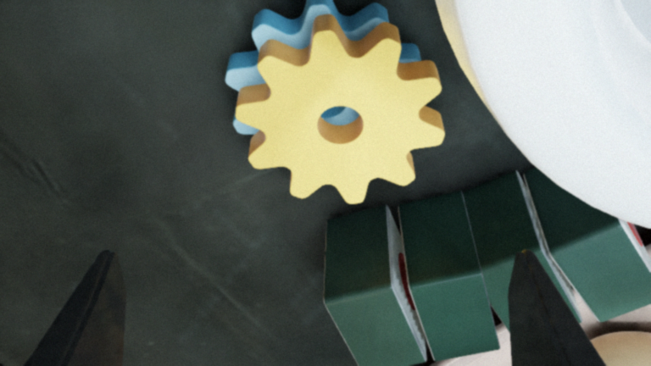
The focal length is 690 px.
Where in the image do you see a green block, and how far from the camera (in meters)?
(461, 325), 0.204 meters

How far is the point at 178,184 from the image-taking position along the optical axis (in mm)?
219

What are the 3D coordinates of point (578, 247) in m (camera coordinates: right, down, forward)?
(0.068, 0.017, 0.184)

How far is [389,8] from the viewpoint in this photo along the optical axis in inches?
7.10

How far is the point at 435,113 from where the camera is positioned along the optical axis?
186 mm

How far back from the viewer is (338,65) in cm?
16.9

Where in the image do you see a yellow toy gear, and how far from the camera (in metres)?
(353,148), 0.185 metres

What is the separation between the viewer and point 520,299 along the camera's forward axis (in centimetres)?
12.5

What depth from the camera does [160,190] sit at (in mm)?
220

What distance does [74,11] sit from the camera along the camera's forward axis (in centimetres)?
18.1

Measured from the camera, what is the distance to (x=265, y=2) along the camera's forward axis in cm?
17.9

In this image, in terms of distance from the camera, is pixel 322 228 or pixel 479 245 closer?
pixel 479 245

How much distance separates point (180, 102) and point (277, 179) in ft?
0.129

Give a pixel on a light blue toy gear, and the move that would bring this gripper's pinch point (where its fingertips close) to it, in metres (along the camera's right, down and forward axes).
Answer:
(290,29), offset (-0.007, -0.057, 0.046)

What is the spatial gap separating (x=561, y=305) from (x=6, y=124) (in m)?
0.165

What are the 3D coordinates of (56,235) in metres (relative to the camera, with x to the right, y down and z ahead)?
(-0.091, 0.018, 0.233)

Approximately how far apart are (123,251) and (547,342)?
165mm

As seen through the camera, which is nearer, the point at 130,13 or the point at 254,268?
the point at 130,13

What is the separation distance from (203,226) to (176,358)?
7.5cm

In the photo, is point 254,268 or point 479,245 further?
point 254,268
